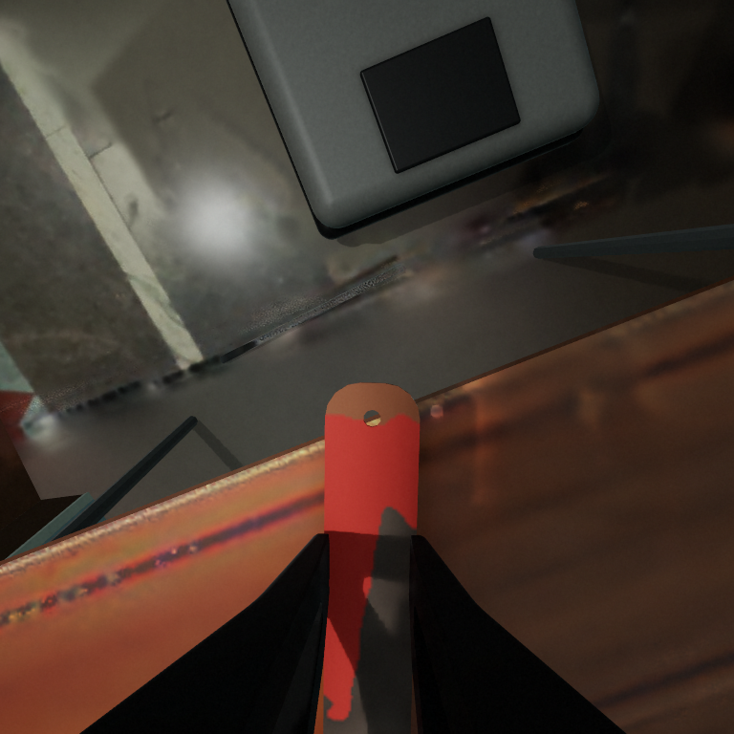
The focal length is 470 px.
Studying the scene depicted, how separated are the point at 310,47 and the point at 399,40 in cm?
12.9

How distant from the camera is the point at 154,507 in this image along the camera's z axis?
139mm

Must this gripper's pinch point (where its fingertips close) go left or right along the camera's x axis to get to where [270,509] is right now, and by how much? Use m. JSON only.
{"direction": "left", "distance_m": 0.029}

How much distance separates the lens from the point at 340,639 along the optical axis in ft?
0.37

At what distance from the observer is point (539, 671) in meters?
0.06

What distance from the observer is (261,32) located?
0.67 m

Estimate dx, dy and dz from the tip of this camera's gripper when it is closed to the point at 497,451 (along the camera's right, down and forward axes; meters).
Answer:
(0.037, -0.020, 0.025)

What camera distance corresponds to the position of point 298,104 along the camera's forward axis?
691 mm

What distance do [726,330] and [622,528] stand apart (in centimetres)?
6.3

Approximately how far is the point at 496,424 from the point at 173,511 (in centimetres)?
9.7

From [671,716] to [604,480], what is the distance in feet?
0.25

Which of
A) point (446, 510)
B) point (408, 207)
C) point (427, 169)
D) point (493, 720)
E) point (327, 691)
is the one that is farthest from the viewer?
point (408, 207)

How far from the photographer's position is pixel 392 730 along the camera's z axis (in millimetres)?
114

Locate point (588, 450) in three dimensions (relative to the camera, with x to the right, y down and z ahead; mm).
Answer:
(63, 24, 135)

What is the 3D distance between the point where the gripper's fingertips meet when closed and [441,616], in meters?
0.04

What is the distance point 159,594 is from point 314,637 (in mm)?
72

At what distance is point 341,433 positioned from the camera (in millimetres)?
106

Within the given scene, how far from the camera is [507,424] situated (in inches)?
5.28

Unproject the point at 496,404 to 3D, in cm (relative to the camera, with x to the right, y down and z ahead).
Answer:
(3.7, 1.1, 13.4)

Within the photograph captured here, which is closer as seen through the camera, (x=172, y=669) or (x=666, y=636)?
(x=172, y=669)

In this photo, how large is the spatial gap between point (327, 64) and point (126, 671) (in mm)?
754

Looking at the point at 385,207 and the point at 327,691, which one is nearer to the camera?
the point at 327,691

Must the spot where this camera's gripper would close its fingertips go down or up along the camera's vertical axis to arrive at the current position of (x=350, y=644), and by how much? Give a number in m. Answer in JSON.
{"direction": "down", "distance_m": 0.022}

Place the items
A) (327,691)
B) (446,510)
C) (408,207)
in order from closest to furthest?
(327,691) < (446,510) < (408,207)

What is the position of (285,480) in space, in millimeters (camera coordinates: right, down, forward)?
(-24, 33, 137)

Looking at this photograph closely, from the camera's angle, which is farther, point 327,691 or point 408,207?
point 408,207

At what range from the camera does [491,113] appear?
69.3cm
